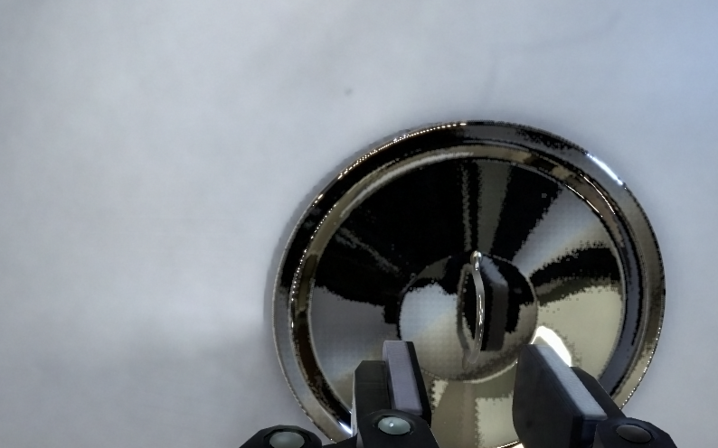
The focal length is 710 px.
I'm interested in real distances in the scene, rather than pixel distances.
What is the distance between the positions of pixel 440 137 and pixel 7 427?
0.14 metres

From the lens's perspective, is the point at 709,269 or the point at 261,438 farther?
the point at 709,269

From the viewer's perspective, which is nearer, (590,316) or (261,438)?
(261,438)

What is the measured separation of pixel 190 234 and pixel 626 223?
107 mm

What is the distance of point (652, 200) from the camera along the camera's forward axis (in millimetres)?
179

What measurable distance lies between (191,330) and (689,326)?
5.12 inches

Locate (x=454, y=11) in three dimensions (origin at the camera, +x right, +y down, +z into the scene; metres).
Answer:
(0.021, -0.048, 0.166)

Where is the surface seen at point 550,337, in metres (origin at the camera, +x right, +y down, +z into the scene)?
(0.049, 0.029, 0.184)

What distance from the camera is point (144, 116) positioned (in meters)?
0.17

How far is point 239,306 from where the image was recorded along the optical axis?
18.2cm

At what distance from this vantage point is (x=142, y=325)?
18.3cm

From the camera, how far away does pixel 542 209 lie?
0.579 ft

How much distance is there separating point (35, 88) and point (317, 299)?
84mm

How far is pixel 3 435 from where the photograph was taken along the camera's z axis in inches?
7.45

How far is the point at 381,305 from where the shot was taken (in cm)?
18.0

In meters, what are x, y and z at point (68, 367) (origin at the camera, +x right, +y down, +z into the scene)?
(-0.077, 0.038, 0.185)

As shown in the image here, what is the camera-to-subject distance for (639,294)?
0.18m

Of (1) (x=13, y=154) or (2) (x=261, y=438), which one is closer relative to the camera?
(2) (x=261, y=438)

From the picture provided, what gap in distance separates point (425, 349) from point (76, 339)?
3.60 inches

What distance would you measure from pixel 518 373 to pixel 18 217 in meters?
0.13

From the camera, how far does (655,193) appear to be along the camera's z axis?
0.18m
